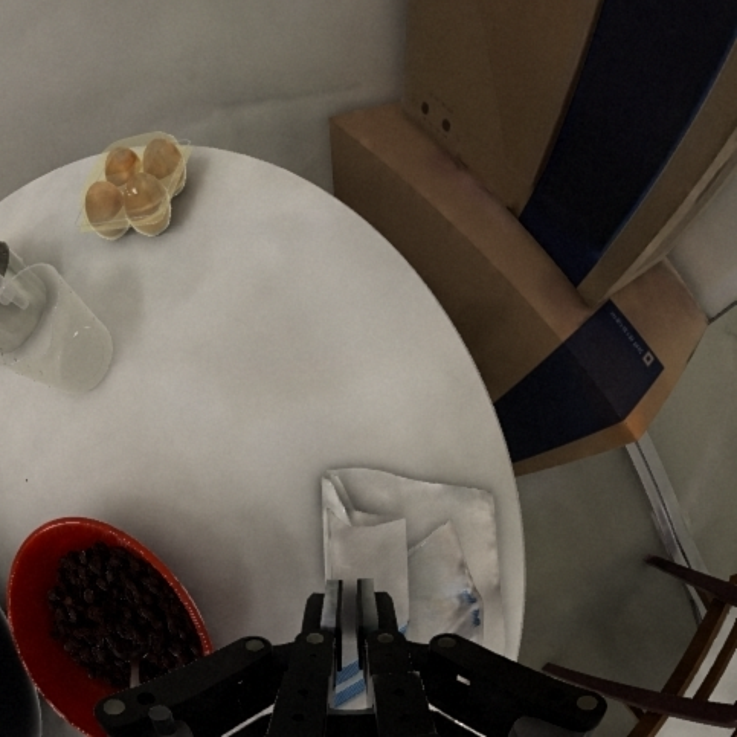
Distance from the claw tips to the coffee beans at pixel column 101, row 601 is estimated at 18.5cm.
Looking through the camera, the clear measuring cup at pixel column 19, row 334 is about 23.2cm away.
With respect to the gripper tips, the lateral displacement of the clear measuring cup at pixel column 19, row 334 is 26.4cm to the left.
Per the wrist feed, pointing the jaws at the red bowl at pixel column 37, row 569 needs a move down.
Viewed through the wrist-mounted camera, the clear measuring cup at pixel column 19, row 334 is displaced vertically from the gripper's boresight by 12.0cm up.
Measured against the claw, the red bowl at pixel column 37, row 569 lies left.
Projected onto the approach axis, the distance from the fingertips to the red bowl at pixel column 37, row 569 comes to 3.6cm.
